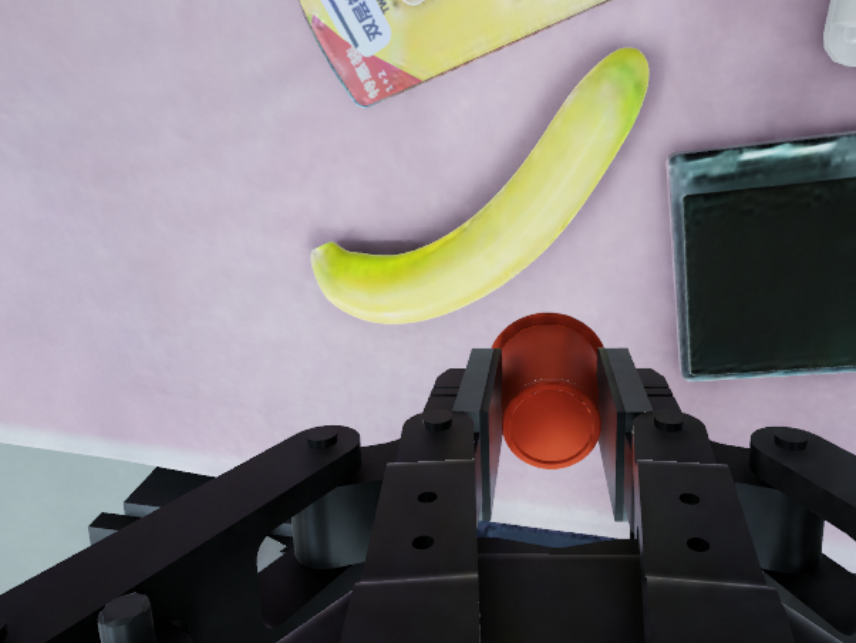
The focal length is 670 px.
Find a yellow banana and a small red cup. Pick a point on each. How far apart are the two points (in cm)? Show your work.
Yellow banana: at (572, 148), depth ≈ 29.7 cm
Small red cup: at (541, 391), depth ≈ 14.2 cm
Offset in the image plane ≈ 7.9 cm
Depth offset = 29.7 − 14.2 = 15.5 cm
Total distance = √(offset in the image plane² + depth offset²) = √(7.9² + 15.5²) = 17.4 cm
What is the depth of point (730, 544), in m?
0.074
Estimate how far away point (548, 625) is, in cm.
7.0
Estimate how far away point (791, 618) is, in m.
0.071
